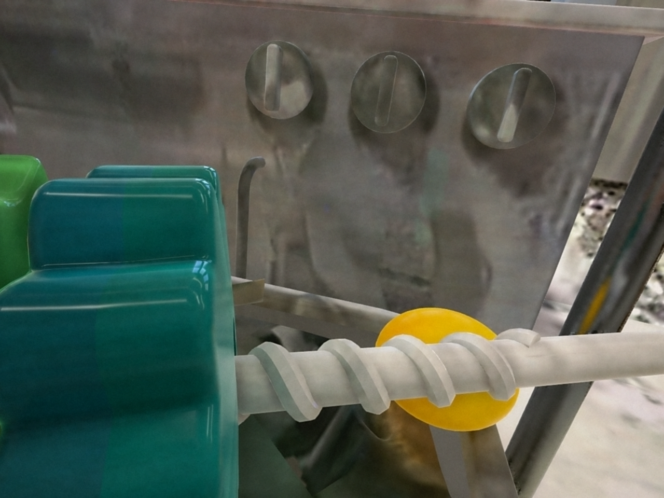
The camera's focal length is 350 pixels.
[request] How far into the scene is the stacking toy located at (x=475, y=364), counting from the camera?
[reply] Depth: 10.7cm.
[request] How far off is the surface at (x=66, y=431) from whoever took this picture?
[reply] The camera is 5.0cm from the surface at (x=66, y=431).
[request] For this image, determine the depth of the surface at (x=310, y=474).
[reply] Approximately 13.5cm.
[request] Next: the surface at (x=655, y=232) or the surface at (x=413, y=69), which is closer to the camera?
[reply] The surface at (x=655, y=232) sits closer.
[request] From where this photo was taken, how far away is the surface at (x=651, y=331)?
[reply] 13.1cm from the camera.
